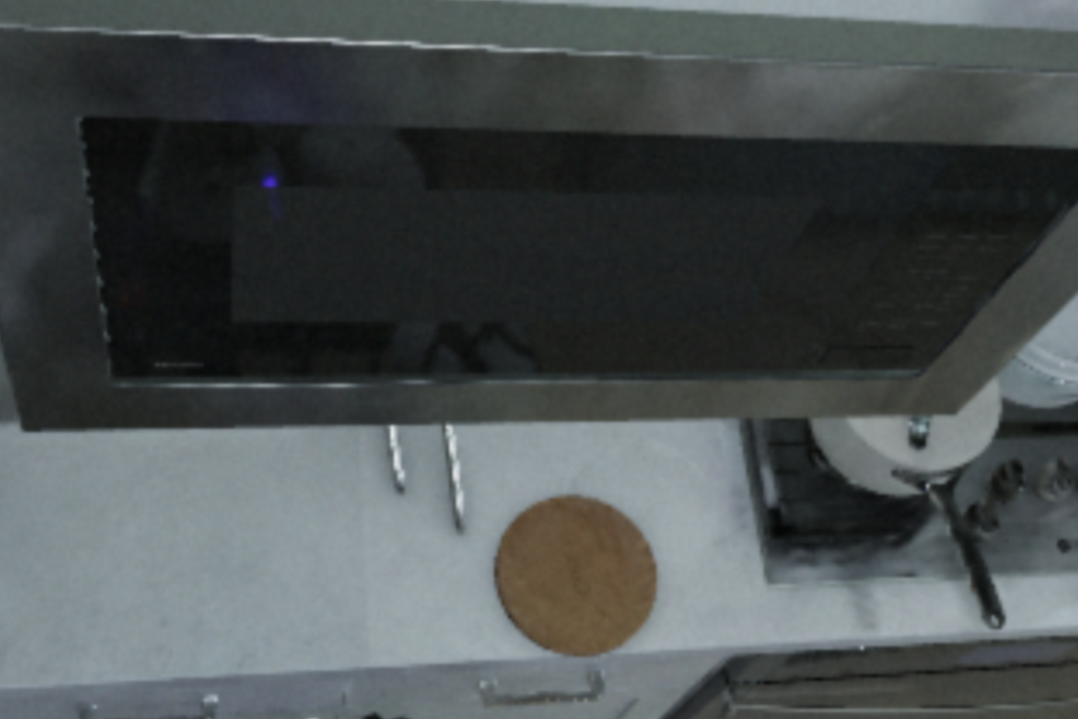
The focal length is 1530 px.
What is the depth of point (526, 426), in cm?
178.3
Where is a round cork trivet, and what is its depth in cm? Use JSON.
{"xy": [571, 544], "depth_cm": 171.5}
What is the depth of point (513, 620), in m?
1.658
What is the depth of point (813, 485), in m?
1.845
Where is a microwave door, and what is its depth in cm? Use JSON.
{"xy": [278, 216], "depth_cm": 90.7}
